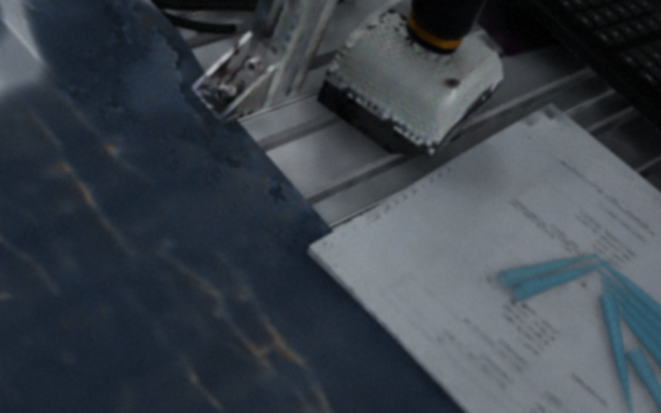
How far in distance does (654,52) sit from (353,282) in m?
0.299

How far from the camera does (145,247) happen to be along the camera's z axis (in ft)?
1.684

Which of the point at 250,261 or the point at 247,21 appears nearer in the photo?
the point at 250,261

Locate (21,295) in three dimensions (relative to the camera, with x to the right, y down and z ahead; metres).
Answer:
(-0.131, 0.038, 0.477)

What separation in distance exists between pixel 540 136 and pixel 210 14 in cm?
20.9

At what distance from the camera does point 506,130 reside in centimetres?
64.6

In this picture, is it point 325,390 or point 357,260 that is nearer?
point 325,390

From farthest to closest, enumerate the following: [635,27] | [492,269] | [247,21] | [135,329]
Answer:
[635,27] → [247,21] → [492,269] → [135,329]

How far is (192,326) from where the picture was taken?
0.492 metres

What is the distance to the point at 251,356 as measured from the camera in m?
0.491

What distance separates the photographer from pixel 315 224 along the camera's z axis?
0.554m

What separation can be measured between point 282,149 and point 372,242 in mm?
73

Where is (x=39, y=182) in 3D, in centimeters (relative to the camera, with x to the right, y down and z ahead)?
(-13.6, -1.2, 52.0)

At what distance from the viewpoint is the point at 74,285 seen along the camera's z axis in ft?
1.602

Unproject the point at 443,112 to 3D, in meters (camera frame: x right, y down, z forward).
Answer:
(0.060, -0.050, 0.574)

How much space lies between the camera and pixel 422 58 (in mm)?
578

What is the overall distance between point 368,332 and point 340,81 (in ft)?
0.492

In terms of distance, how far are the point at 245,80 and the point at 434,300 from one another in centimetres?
16.3

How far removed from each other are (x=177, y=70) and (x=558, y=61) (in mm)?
266

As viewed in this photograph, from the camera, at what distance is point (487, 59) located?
1.940ft

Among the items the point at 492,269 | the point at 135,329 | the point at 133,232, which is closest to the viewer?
the point at 135,329

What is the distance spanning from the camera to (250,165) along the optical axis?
56.7 cm
